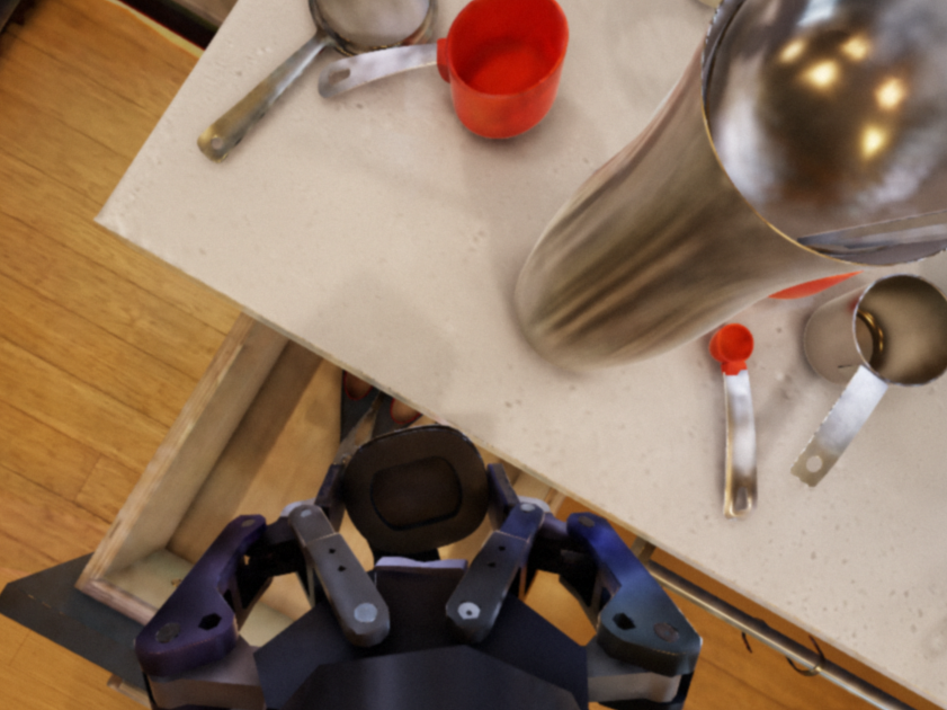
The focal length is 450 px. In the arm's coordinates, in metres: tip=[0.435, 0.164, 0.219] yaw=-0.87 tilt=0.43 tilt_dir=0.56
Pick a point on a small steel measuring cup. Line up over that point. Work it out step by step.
Small steel measuring cup: pixel (894, 329)
Where the gripper would land: (403, 460)
Offset right in the picture ≈ 0.286 m
Offset up in the picture ≈ 0.082 m
Picture right, in the arm's axes = (cos(yaw), sin(yaw)) = (cos(-0.87), sin(-0.87)) = (0.645, -0.764)
Picture up, in the arm's axes = (-sin(yaw), cos(yaw)) = (0.764, 0.645)
Move = offset right × picture right + offset up × picture up = 0.286 × (0.645, -0.764) + 0.082 × (0.764, 0.645) = (0.247, -0.166) m
Target = tip + move = (0.435, 0.164) + (0.247, -0.166) = (0.682, -0.002) m
Length of the move = √(0.247² + (-0.166)²) = 0.298 m
Lined up to begin with (within 0.02 m)? 0.298 ≥ 0.02, so no
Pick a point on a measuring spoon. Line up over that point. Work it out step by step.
Measuring spoon: pixel (731, 354)
Where the gripper would land: (403, 460)
Offset right in the picture ≈ 0.189 m
Offset up in the picture ≈ 0.067 m
Picture right, in the arm's axes = (cos(yaw), sin(yaw)) = (cos(-0.87), sin(-0.87)) = (0.645, -0.764)
Picture up, in the arm's axes = (-sin(yaw), cos(yaw)) = (0.764, 0.645)
Move = offset right × picture right + offset up × picture up = 0.189 × (0.645, -0.764) + 0.067 × (0.764, 0.645) = (0.173, -0.101) m
Target = tip + move = (0.435, 0.164) + (0.173, -0.101) = (0.608, 0.063) m
Length of the move = √(0.173² + (-0.101)²) = 0.200 m
Lined up to begin with (within 0.02 m)? 0.200 ≥ 0.02, so no
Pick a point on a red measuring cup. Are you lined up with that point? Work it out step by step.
Red measuring cup: pixel (524, 27)
Where the gripper would land: (403, 460)
Offset right in the picture ≈ 0.062 m
Offset up in the picture ≈ 0.246 m
Picture right, in the arm's axes = (cos(yaw), sin(yaw)) = (cos(-0.87), sin(-0.87)) = (0.645, -0.764)
Picture up, in the arm's axes = (-sin(yaw), cos(yaw)) = (0.764, 0.645)
Move = offset right × picture right + offset up × picture up = 0.062 × (0.645, -0.764) + 0.246 × (0.764, 0.645) = (0.228, 0.111) m
Target = tip + move = (0.435, 0.164) + (0.228, 0.111) = (0.663, 0.275) m
Length of the move = √(0.228² + 0.111²) = 0.254 m
Lined up (within 0.02 m)? 0.254 ≥ 0.02, so no
